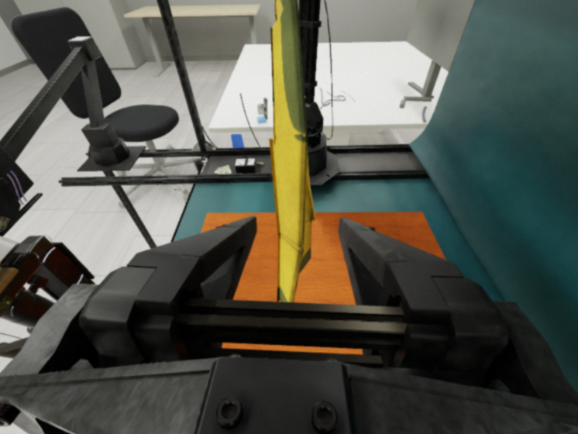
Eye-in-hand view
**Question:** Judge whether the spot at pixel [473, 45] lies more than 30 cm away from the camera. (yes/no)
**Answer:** Yes.

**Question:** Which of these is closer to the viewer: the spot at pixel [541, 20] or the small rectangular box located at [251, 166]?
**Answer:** Closer: the spot at pixel [541, 20]

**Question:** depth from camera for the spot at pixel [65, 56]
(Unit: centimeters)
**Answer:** Estimated at 146.1 cm.

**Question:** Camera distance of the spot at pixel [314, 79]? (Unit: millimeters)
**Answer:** I'd say 610 mm.

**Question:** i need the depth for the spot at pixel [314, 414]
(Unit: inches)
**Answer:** Depth: 1.7 in.

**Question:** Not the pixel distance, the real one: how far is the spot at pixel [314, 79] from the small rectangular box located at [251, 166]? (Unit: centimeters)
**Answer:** Just about 30.9 cm.

